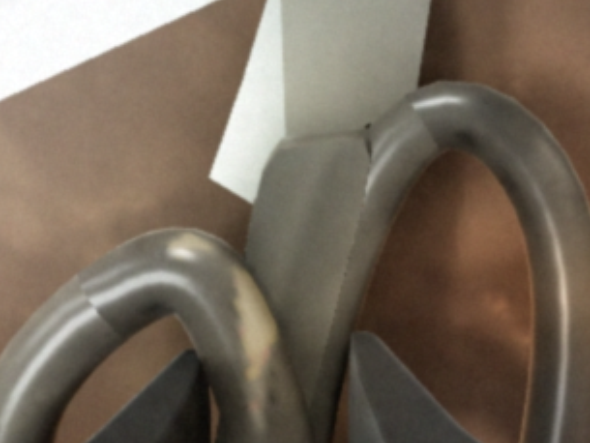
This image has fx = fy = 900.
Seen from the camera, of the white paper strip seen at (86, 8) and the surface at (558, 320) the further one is the white paper strip seen at (86, 8).
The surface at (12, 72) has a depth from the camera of 14.7 cm.
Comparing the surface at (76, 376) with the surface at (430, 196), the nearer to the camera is the surface at (76, 376).
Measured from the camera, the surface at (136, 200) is 15.0 cm away.
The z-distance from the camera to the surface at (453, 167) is 14.9 cm.
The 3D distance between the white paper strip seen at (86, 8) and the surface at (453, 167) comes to 6.6 cm.
